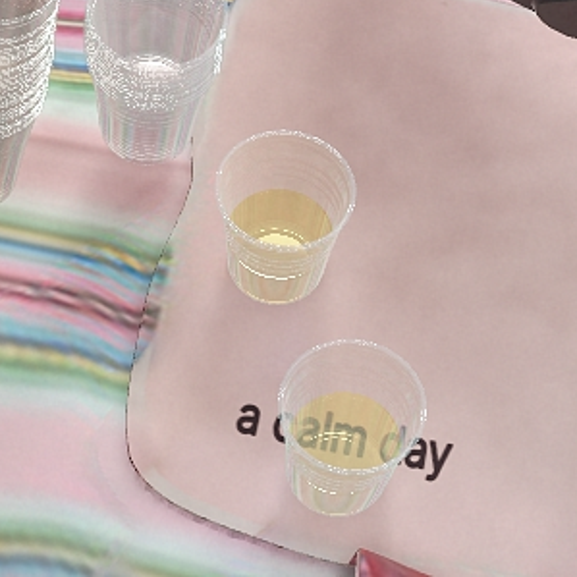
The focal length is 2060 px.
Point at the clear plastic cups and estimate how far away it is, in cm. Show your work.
Pixel: (151, 12)
Edge pixels: (85, 11), (227, 11)
Span in the image = 227 - 85 = 142 px
Real span ≈ 6.7 cm
Distance = focal length · real span / span in the image = 2060 · 6.7 / 142 = 97.2 cm
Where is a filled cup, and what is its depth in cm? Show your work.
Pixel: (294, 211)
Edge pixels: (273, 131), (305, 296)
Span in the image = √((305 - 273)² + (296 - 131)²) = 168 px
Real span ≈ 8.6 cm
Distance = focal length · real span / span in the image = 2060 · 8.6 / 168 = 105.5 cm
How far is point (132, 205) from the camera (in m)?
1.041
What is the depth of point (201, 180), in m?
1.054
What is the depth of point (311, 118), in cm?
108.3
